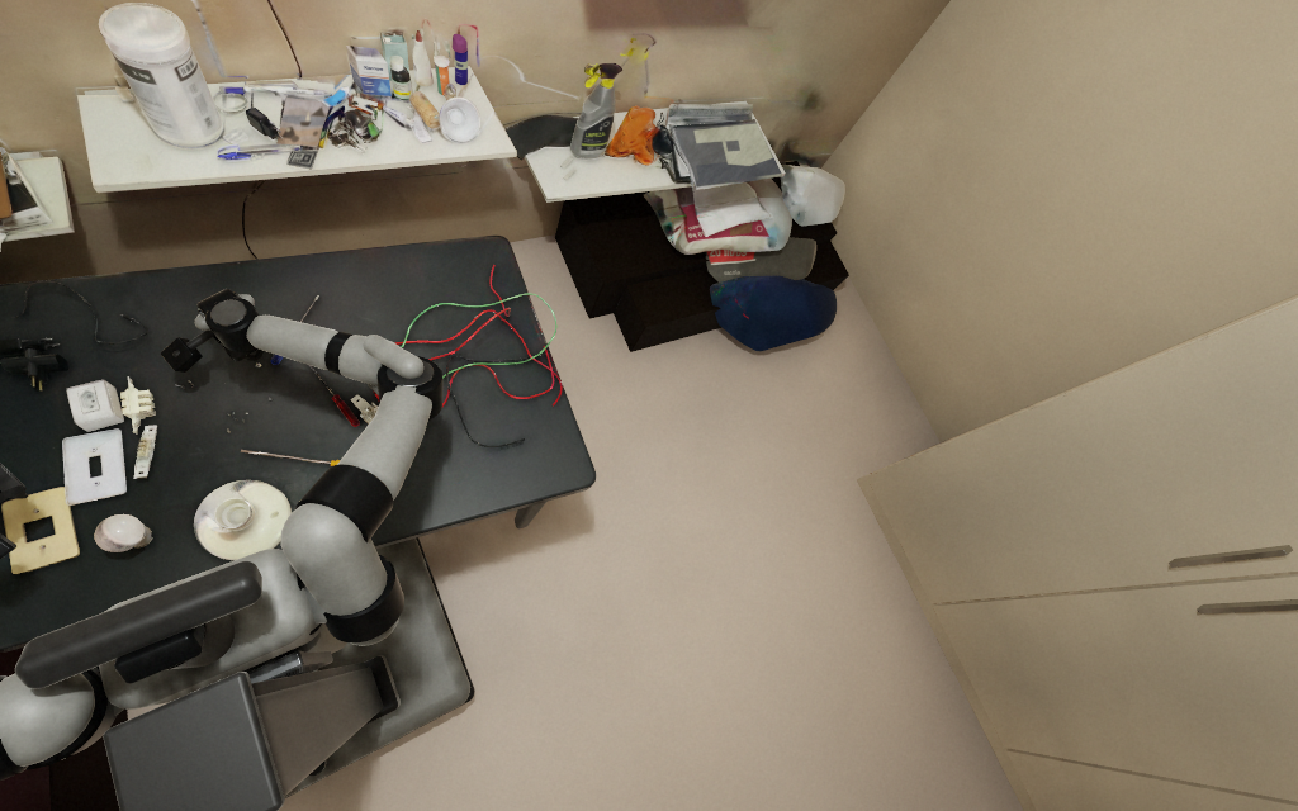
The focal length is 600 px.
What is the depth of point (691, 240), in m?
2.037
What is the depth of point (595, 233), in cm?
207.2
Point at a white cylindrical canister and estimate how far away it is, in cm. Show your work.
Position in the image: (161, 95)
Endpoints: (140, 106), (202, 72)
Apparent size = sqrt((202 - 140)^2 + (106 - 72)^2) = 71 px
True size ≈ 12.8 cm
Depth = focal length * true size / apparent size = 600 * 12.8 / 71 = 108.2 cm
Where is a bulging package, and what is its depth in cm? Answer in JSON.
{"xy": [686, 227], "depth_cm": 204.6}
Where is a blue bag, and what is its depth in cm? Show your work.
Position in the image: (742, 316)
Endpoints: (772, 276), (775, 346)
Apparent size = sqrt((775 - 772)^2 + (346 - 276)^2) = 70 px
True size ≈ 26.9 cm
Depth = focal length * true size / apparent size = 600 * 26.9 / 70 = 230.6 cm
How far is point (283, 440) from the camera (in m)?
1.115
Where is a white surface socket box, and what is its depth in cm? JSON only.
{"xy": [93, 413], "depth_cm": 100.5}
